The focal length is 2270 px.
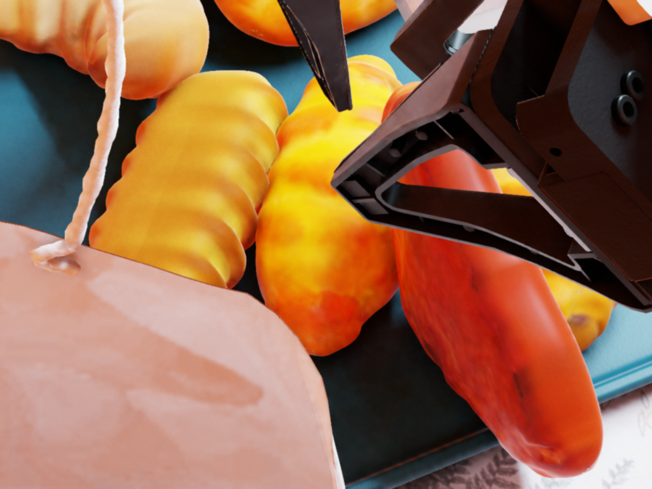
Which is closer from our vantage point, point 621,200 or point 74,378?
point 621,200

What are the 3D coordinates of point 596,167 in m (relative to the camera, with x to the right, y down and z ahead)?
(0.050, -0.014, 0.422)

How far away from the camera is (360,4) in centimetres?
90.1

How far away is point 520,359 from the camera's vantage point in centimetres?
75.1

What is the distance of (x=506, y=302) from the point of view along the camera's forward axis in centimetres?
75.2

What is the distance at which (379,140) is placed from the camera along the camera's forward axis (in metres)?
0.481

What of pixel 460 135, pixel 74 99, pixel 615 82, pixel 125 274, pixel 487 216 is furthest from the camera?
pixel 74 99

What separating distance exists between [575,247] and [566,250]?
0.033 ft

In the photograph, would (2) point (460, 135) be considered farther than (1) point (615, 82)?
Yes

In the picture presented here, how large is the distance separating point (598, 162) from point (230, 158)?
42.2cm

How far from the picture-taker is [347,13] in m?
0.900

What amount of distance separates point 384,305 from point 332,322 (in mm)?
32

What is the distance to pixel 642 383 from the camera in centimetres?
82.0

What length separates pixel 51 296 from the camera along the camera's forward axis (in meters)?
0.573

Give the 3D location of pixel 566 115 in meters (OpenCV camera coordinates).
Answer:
(0.044, -0.024, 0.414)

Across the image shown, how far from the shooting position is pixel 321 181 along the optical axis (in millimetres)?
833

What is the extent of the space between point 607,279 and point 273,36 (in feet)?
1.441
